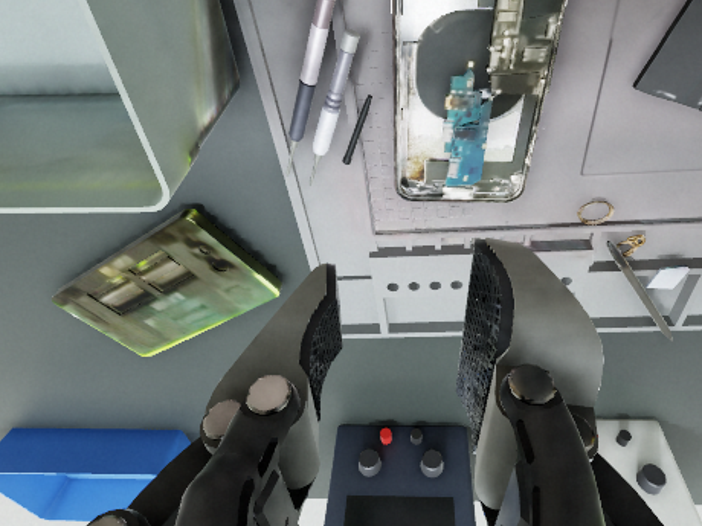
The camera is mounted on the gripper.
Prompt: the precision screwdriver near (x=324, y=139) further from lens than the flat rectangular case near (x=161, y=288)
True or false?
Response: false

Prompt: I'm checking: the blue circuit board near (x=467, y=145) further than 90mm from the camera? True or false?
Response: true

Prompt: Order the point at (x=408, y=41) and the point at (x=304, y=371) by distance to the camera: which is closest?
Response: the point at (x=304, y=371)

